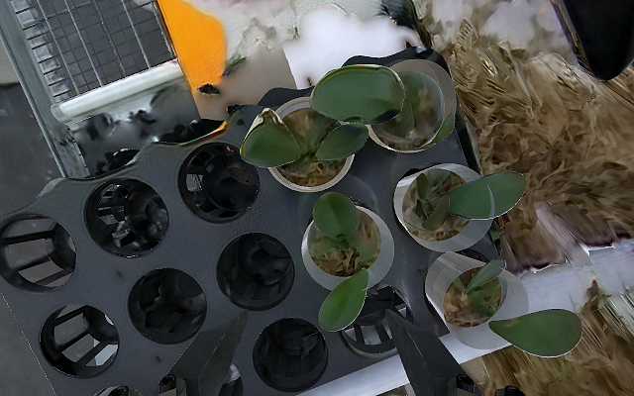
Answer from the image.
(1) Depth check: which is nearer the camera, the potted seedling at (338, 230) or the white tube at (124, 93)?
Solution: The potted seedling.
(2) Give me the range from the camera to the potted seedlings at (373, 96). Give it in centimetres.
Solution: 19.7 centimeters.
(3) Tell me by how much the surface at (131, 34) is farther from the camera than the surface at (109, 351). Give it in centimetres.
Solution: 16.8 centimeters.
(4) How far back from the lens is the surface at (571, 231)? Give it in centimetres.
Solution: 28.6 centimeters.
